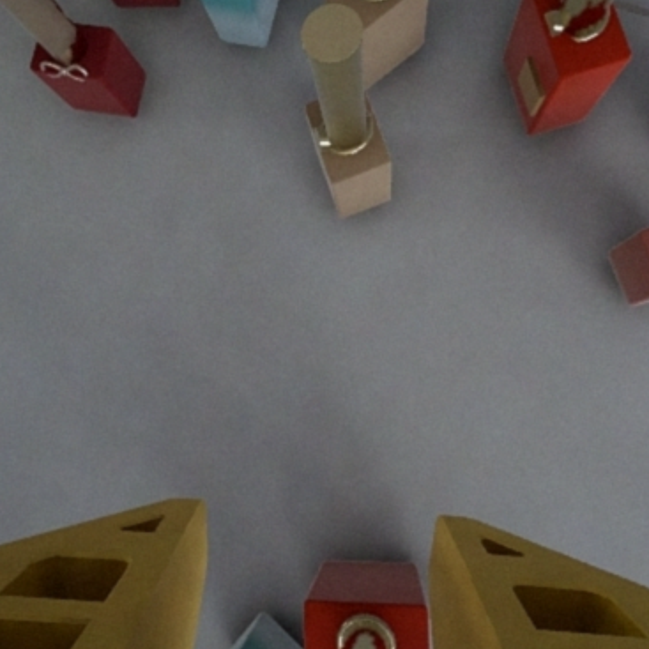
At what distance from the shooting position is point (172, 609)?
6.8cm

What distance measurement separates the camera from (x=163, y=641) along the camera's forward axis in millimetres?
65

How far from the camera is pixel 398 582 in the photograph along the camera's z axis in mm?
187

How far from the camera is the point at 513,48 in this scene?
0.699ft

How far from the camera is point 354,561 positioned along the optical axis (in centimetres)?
21.0

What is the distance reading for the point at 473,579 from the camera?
6.6cm

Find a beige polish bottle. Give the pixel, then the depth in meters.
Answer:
(359, 183), 0.197 meters

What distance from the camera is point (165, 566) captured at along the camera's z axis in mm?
64

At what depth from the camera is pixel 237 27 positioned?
0.229 metres
